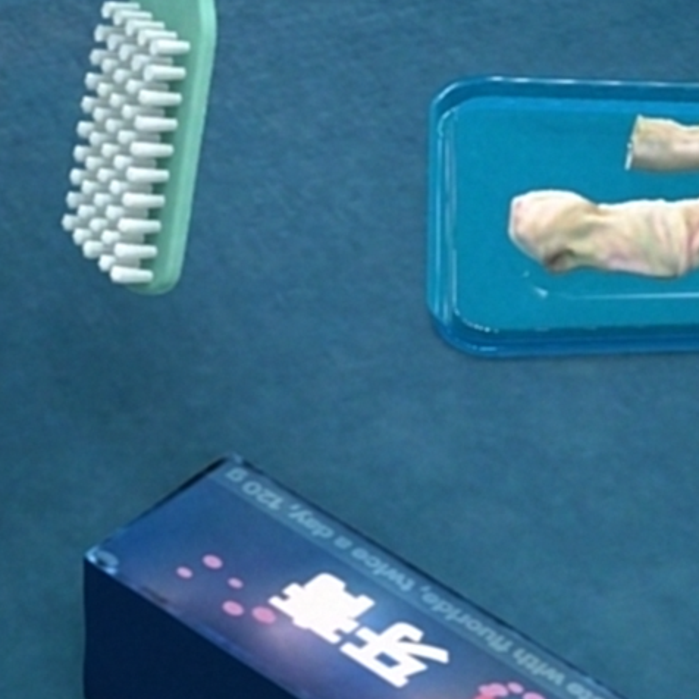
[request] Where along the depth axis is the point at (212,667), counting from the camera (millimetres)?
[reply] 872 millimetres
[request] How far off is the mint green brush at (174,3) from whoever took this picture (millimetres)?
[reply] 896 millimetres
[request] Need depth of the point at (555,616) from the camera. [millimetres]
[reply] 939 millimetres
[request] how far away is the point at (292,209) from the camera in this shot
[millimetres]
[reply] 1064 millimetres
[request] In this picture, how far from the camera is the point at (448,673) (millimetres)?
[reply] 863 millimetres
